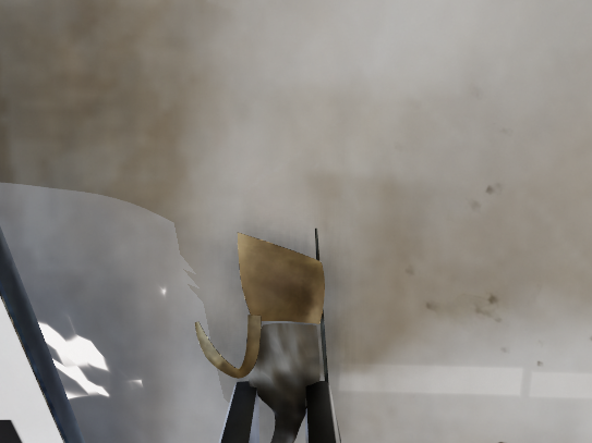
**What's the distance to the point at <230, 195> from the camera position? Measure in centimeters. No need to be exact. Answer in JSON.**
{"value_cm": 13}

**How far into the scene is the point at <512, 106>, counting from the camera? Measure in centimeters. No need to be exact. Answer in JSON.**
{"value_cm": 12}

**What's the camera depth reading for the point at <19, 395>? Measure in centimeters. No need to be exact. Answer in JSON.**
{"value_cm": 10}

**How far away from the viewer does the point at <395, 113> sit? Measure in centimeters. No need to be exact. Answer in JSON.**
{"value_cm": 12}

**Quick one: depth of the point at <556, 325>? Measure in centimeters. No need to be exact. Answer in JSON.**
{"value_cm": 14}

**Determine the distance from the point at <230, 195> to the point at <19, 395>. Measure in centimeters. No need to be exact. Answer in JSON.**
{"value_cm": 7}

